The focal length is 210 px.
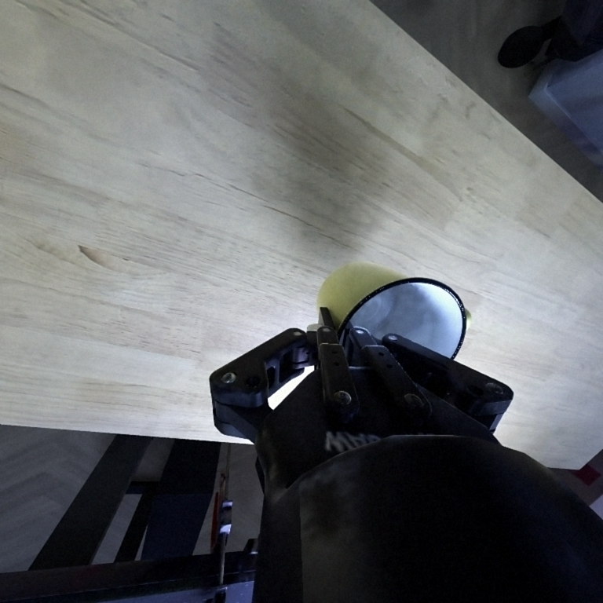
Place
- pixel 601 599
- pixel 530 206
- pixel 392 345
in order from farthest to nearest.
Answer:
1. pixel 530 206
2. pixel 392 345
3. pixel 601 599

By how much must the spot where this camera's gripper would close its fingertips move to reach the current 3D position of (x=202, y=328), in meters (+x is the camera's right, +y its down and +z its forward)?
(-0.139, 0.017, 0.070)

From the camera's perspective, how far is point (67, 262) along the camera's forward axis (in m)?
0.20

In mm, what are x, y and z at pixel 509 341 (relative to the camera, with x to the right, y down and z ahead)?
(352, 67, 354)

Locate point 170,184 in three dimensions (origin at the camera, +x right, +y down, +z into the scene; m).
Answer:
(-0.118, -0.105, 0.189)

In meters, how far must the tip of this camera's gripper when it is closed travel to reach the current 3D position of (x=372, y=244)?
0.12

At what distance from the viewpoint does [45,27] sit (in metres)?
0.14

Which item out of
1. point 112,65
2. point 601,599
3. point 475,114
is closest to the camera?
point 601,599

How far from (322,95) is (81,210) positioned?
23.6cm

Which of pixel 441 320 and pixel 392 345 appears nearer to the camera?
pixel 392 345

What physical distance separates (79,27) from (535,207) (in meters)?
0.48

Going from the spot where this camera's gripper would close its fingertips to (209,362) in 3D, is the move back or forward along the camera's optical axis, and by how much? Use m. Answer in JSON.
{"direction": "forward", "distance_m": 0.088}

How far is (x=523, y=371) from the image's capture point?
394 millimetres

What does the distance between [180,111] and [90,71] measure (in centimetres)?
6.1

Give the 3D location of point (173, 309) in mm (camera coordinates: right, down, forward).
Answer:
(-141, 9, 231)

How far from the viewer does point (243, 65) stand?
169 millimetres

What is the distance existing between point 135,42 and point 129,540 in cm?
178.0

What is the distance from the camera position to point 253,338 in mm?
262

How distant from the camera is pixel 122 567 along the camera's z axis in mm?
317

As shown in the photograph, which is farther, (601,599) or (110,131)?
(110,131)

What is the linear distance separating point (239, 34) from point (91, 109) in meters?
0.13

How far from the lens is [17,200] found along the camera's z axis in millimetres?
174

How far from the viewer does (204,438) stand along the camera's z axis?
1.011 ft

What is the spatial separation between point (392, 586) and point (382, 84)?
0.29 meters

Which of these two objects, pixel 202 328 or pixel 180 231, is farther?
pixel 202 328

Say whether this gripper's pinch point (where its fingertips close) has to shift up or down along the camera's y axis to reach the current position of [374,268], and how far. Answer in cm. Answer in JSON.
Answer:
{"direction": "up", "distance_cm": 4.1}

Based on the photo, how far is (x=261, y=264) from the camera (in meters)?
0.23
